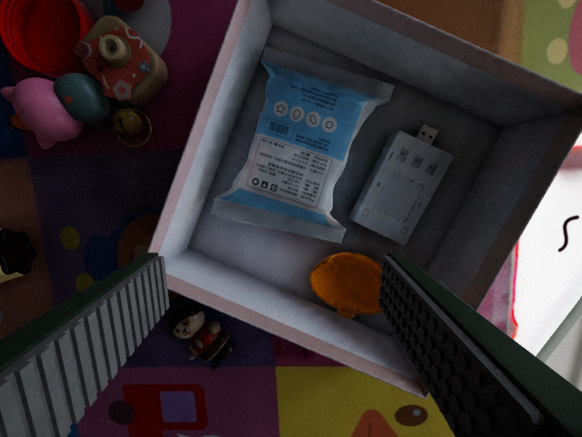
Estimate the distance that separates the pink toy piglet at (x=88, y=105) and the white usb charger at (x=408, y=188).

24.3 centimetres

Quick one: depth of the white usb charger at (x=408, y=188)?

20.0 centimetres

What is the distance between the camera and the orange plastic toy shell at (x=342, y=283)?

22.9 centimetres

